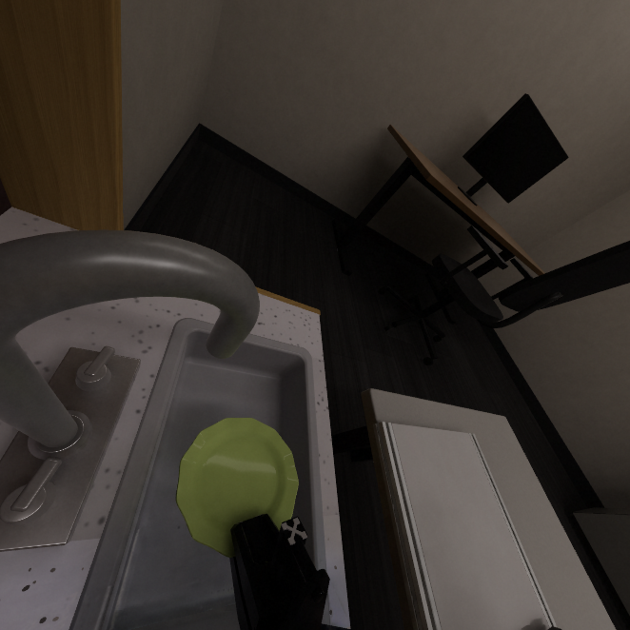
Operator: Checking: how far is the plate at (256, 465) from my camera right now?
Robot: That's 0.192 m.
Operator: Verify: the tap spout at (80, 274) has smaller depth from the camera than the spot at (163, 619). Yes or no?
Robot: Yes.
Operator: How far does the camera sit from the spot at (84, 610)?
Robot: Depth: 0.127 m.
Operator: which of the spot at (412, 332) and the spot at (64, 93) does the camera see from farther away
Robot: I'd go with the spot at (412, 332).
